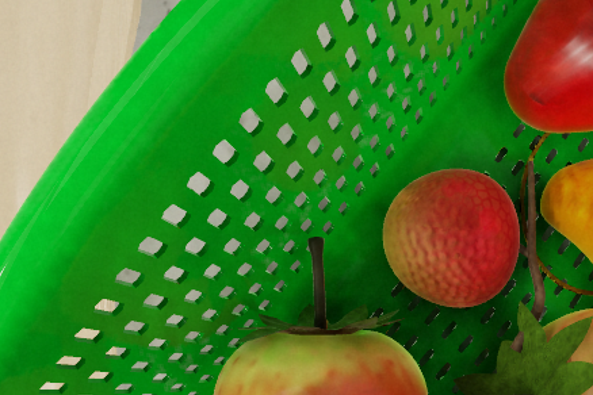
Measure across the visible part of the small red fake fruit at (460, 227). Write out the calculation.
Actual span ≈ 3.7 cm
Edge pixels: (455, 169), (467, 306)
Span in pixels = √((467 - 455)² + (306 - 169)²) = 138 px
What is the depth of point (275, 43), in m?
0.077
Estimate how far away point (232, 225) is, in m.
0.102
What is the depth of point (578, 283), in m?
0.147
